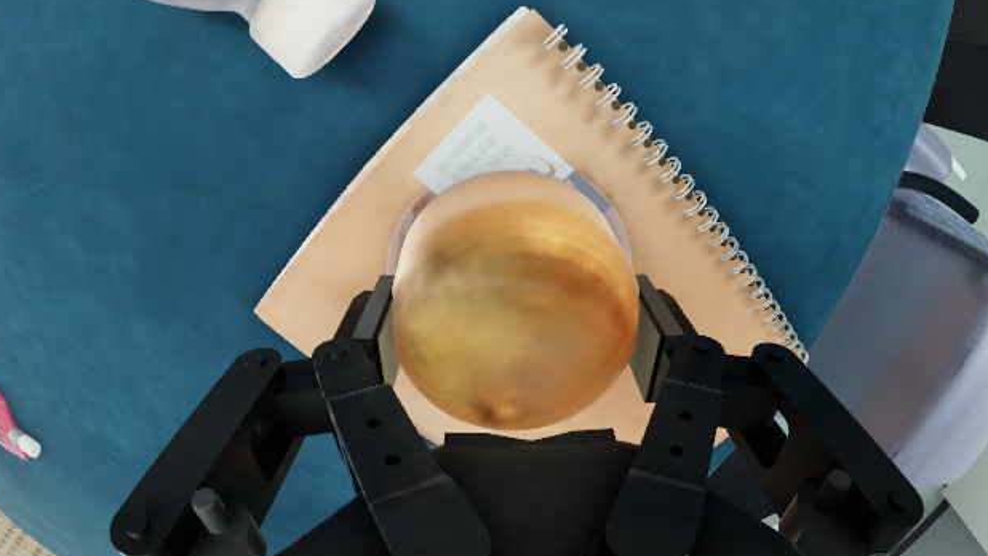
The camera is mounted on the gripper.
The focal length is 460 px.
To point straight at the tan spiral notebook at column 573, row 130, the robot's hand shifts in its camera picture up.
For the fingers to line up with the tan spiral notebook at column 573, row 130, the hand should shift 1.9cm right.
